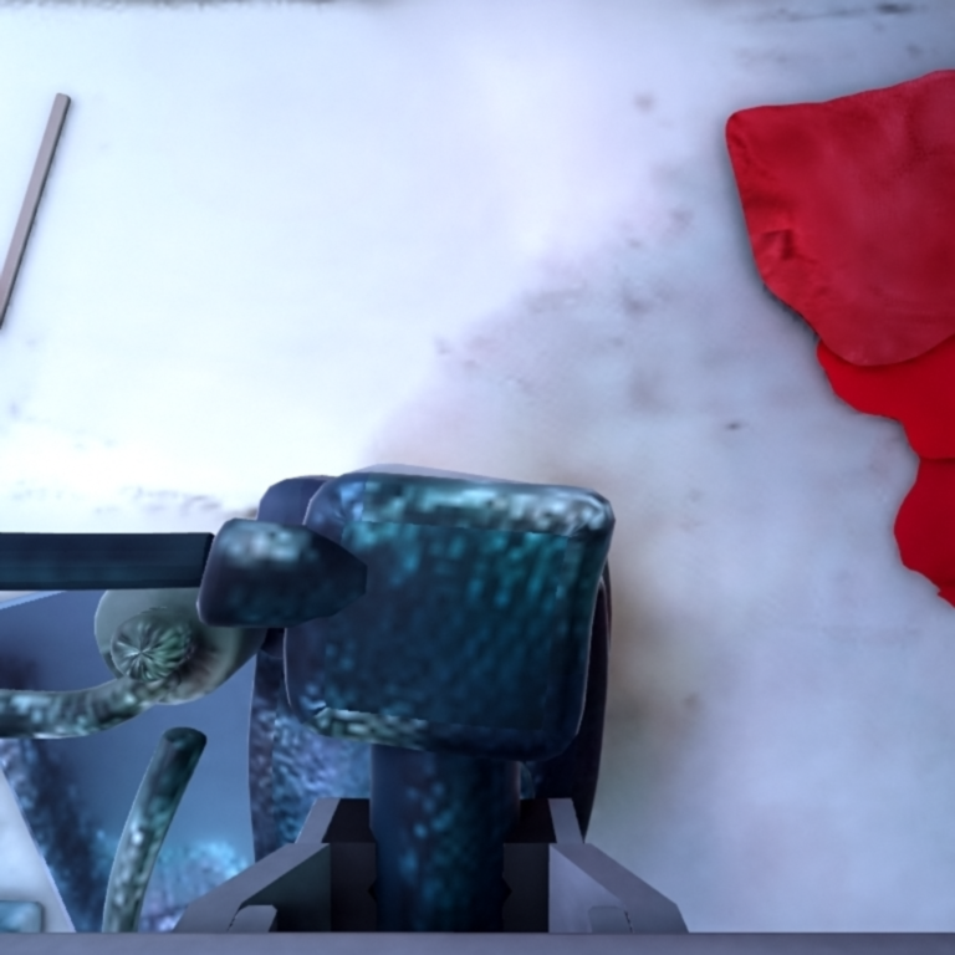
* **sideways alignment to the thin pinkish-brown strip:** 21.0 cm to the left
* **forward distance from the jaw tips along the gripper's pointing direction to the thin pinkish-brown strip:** 16.4 cm
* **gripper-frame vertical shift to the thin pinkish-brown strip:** 15.7 cm up
